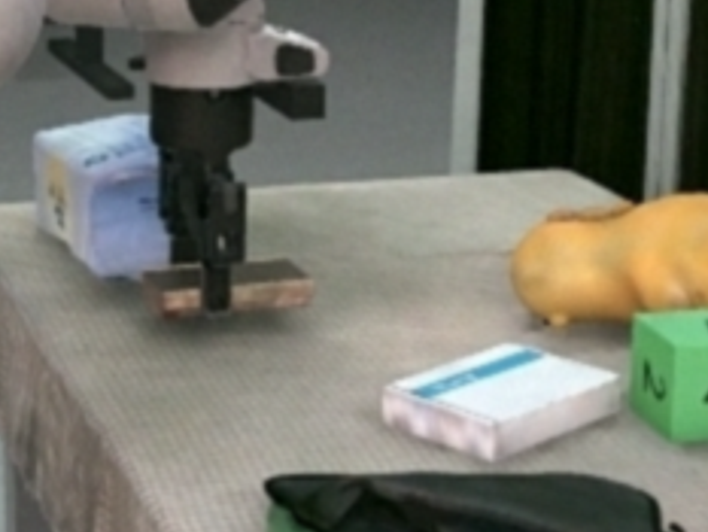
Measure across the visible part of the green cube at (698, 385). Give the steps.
Actual size ~ 8.8 cm
Endpoints: (698, 310), (698, 440)
Size in pixels = 440 - 310 = 130 px
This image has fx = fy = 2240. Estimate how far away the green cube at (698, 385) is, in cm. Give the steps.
Depth = focal length * actual size / size in pixels = 2240 * 8.8 / 130 = 151.6 cm
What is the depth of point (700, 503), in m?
1.341
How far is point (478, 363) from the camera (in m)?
1.502
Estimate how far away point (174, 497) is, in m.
1.341
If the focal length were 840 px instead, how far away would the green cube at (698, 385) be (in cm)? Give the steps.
Depth = focal length * actual size / size in pixels = 840 * 8.8 / 130 = 56.9 cm
